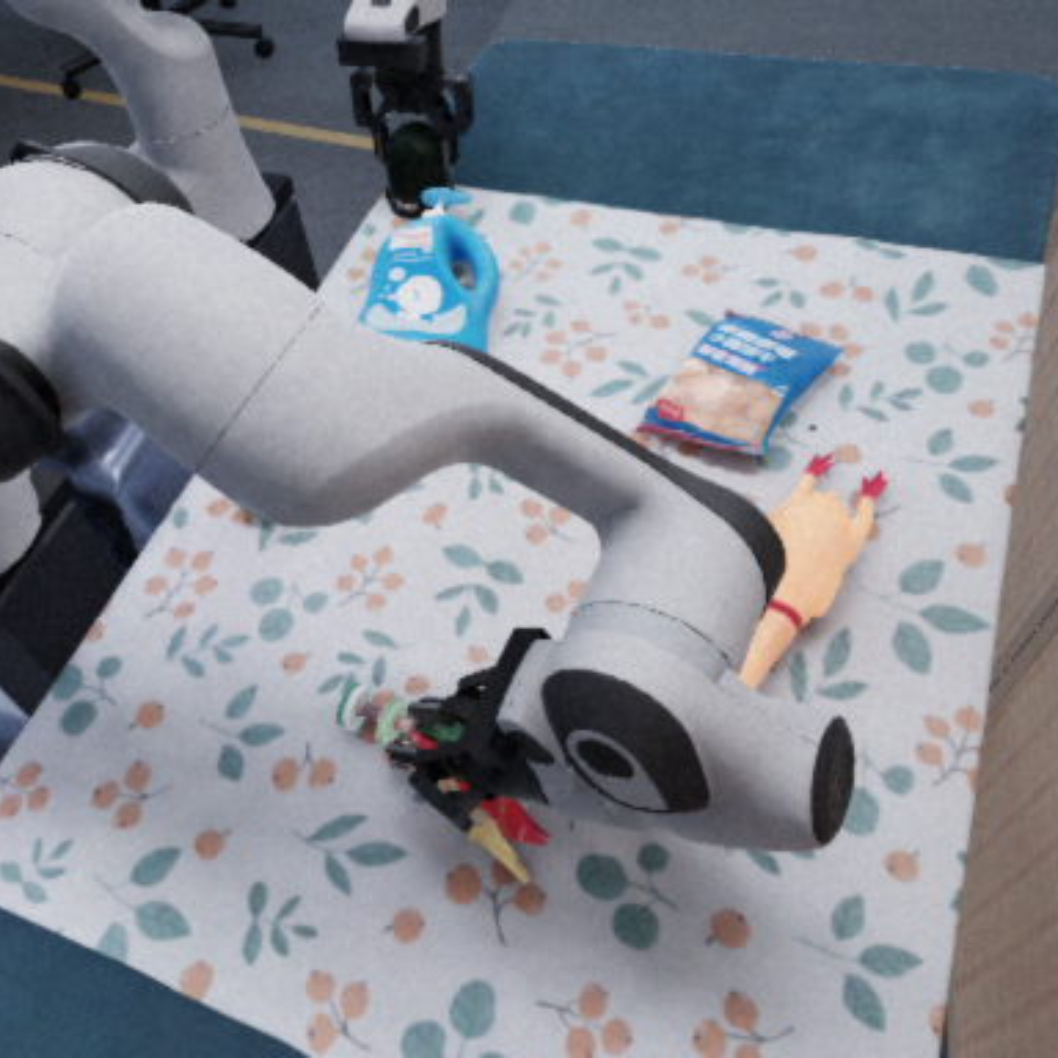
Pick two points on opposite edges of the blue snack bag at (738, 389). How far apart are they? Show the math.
Physical size ≈ 10.6 cm
Edges: (691, 352), (780, 421)
Size in pixels = √((780 − 691)² + (421 − 352)²) = 113 px
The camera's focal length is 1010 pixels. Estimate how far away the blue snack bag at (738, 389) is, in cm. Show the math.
Distance = focal length × physical size ÷ size in pixels = 1010 × 10.6 ÷ 113 = 94.7 cm
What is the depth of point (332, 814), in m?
0.79
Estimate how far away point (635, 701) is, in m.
0.51
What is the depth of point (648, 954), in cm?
69.1
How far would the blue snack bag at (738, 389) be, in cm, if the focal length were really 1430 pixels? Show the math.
Distance = focal length × physical size ÷ size in pixels = 1430 × 10.6 ÷ 113 = 134.1 cm
